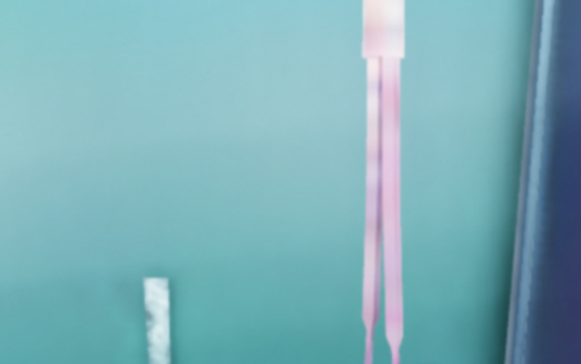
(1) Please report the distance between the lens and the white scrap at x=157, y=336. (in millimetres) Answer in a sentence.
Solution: From the lens, the white scrap at x=157, y=336 is about 255 mm away.
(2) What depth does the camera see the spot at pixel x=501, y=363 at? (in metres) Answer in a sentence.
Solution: From the lens, the spot at pixel x=501, y=363 is about 0.251 m away.
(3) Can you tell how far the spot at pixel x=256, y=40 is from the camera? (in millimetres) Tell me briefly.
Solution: The spot at pixel x=256, y=40 sits 248 mm from the camera.
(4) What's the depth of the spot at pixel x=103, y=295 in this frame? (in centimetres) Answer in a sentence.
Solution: The spot at pixel x=103, y=295 is at a depth of 25.6 cm.
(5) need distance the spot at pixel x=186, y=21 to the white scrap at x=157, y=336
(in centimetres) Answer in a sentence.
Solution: The vector from the spot at pixel x=186, y=21 to the white scrap at x=157, y=336 has a length of 8.6 cm.
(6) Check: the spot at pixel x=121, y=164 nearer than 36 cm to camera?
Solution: yes
